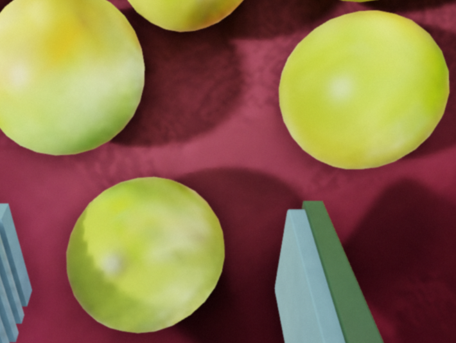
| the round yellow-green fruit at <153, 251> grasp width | 3.1 centimeters |
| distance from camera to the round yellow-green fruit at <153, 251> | 8.5 centimeters |
